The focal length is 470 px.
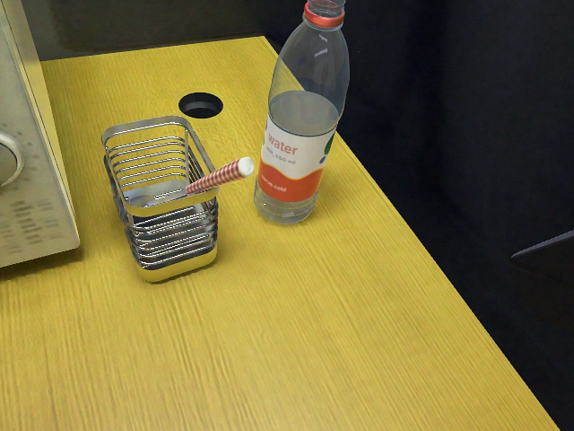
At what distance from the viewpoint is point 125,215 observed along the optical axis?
0.365 metres

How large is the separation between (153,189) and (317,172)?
6.61 inches

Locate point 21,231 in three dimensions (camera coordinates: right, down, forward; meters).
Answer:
(-0.210, 0.012, 0.370)

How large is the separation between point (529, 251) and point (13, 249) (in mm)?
392

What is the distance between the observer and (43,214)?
0.367 meters

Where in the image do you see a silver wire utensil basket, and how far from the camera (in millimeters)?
[168, 228], 371 millimeters

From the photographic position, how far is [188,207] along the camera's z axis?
46.3 cm

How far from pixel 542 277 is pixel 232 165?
24.9cm

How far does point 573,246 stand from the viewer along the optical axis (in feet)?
0.307

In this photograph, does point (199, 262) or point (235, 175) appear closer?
point (235, 175)

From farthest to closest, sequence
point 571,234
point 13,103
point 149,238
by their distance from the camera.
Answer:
point 149,238, point 13,103, point 571,234

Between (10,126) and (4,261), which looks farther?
(4,261)

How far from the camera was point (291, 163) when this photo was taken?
0.413 m

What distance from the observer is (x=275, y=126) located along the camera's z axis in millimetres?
395

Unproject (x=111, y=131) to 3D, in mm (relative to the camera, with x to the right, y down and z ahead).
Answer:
(-150, -72, 399)

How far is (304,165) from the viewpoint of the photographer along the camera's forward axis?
41.5 cm

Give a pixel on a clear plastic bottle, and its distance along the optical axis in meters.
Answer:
[326,75], 0.354 meters

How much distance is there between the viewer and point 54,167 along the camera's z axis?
0.344 metres

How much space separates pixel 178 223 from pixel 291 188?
11.5 centimetres
